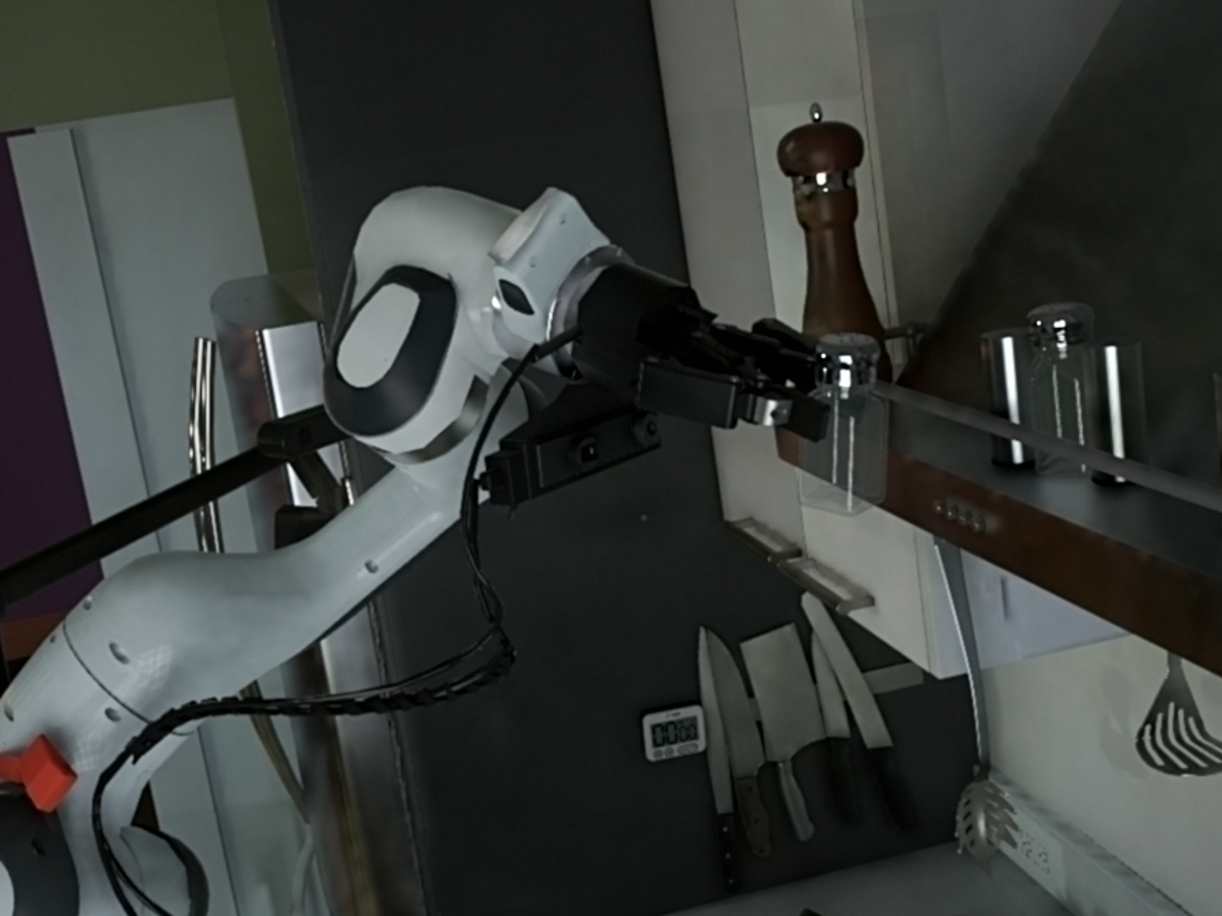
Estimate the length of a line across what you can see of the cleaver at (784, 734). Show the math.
Physical size: about 8.3 cm
Edges: (763, 740), (823, 725)
Size in the image = sqrt((823 - 763)^2 + (740 - 725)^2) = 62 px
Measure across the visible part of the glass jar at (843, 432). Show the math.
Physical size: about 7.1 cm
Edges: (840, 513), (845, 386)
Size in the image = sqrt((845 - 840)^2 + (513 - 386)^2) = 127 px
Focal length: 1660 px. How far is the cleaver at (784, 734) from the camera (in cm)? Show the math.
Distance from the camera = focal length * physical size / size in the image = 1660 * 8.3 / 62 = 222.2 cm
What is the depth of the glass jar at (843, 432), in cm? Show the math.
Distance from the camera = focal length * physical size / size in the image = 1660 * 7.1 / 127 = 92.8 cm
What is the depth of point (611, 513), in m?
2.074
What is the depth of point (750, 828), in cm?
217.6
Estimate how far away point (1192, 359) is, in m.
0.942
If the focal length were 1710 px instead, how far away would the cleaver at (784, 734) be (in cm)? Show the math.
Distance from the camera = focal length * physical size / size in the image = 1710 * 8.3 / 62 = 228.9 cm
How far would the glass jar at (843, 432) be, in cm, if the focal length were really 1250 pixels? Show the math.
Distance from the camera = focal length * physical size / size in the image = 1250 * 7.1 / 127 = 69.9 cm
